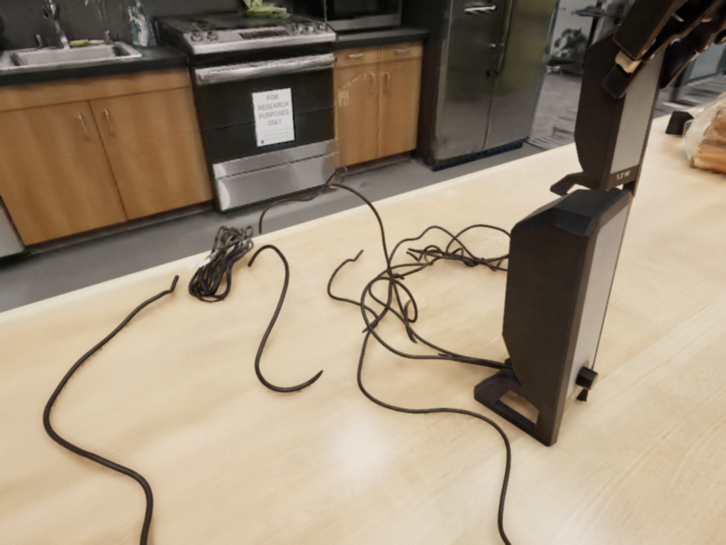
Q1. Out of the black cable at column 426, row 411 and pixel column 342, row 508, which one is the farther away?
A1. the black cable at column 426, row 411

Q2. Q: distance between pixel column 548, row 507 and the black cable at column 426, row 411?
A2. around 3.9in

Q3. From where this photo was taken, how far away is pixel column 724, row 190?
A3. around 26.1in

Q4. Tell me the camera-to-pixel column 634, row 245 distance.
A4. around 21.2in

